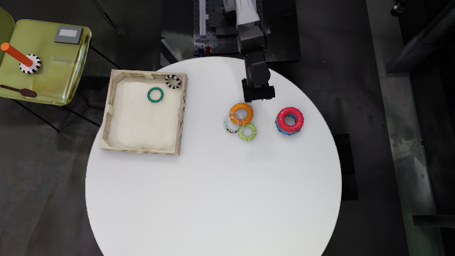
The estimated width of the grey box located at <65, 31> is 0.14 m.
The distance between the lens and the stacking post located at <30, 64> is 1.59 m.
The width of the wooden crate located at <158, 130> is 0.29 m.
For the red ring located at <281, 121>, the width is 0.09 m.
Between the olive green chair located at <20, 35> and the wooden crate located at <158, 130>, the nearer to the camera turns out to be the wooden crate.
